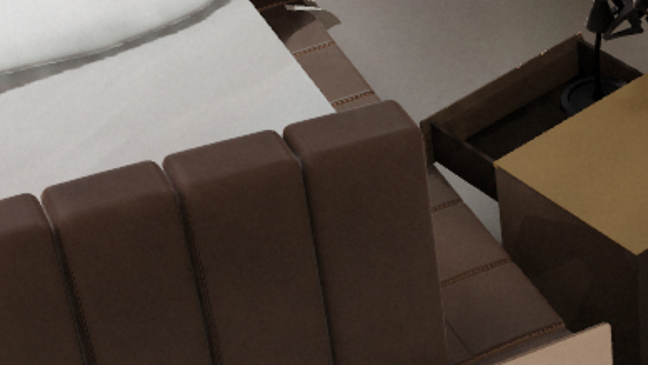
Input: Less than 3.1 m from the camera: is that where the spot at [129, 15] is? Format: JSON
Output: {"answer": false}
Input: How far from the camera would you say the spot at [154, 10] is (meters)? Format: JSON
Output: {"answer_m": 4.26}
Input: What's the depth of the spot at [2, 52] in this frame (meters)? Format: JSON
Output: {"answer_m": 4.17}
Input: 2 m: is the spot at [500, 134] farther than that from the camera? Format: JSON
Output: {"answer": true}
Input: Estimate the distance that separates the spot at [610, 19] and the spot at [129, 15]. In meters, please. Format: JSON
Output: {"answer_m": 1.06}
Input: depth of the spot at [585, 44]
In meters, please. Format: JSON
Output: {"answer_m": 4.19}
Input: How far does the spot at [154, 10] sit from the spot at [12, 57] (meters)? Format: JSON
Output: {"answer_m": 0.33}
